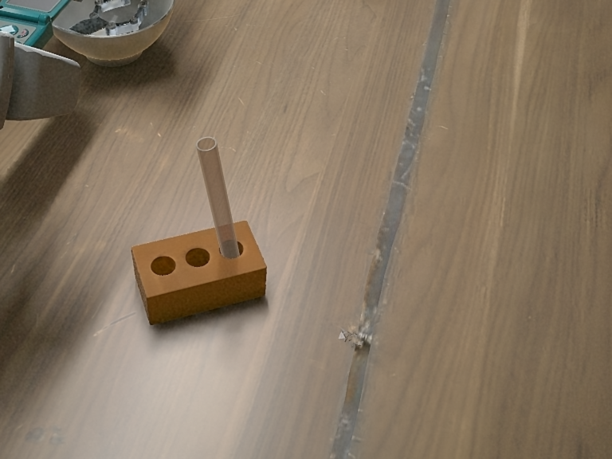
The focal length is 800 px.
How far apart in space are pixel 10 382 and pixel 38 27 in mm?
292

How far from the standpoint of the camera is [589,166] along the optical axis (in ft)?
2.639

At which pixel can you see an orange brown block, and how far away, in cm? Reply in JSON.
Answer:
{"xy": [173, 261], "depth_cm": 64.1}

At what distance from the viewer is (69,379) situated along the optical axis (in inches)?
23.84

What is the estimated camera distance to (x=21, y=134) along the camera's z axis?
0.777 m

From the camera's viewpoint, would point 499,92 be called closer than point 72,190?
No

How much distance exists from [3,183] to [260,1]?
39.1cm

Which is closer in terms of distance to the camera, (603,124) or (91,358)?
(91,358)

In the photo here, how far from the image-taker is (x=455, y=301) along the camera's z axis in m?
0.680

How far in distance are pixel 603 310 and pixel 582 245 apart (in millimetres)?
72

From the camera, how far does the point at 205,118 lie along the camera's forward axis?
31.94 inches

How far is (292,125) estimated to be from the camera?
814 millimetres

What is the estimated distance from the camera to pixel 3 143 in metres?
0.767

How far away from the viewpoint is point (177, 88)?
83.9 cm

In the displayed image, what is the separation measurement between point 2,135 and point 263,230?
0.278 m

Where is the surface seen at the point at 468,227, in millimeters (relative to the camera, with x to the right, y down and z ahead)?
(151, -2, 738)

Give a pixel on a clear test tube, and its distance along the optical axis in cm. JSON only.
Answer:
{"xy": [214, 184], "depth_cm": 58.7}

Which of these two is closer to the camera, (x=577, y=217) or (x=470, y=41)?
(x=577, y=217)

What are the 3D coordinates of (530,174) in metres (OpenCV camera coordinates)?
(0.223, -0.054, 0.790)
